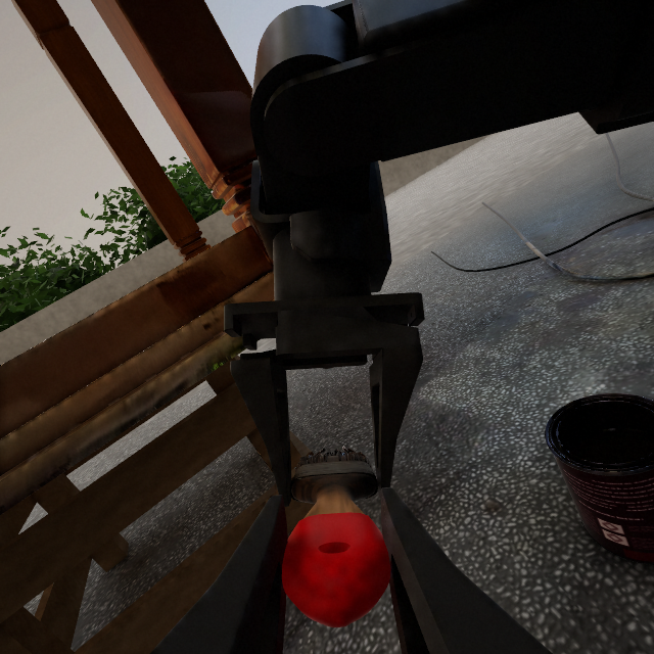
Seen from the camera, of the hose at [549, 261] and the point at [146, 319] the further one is the hose at [549, 261].
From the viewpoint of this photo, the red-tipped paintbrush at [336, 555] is 86 mm away.
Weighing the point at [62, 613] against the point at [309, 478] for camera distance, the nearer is the point at [309, 478].
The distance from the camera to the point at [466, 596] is 59 mm.
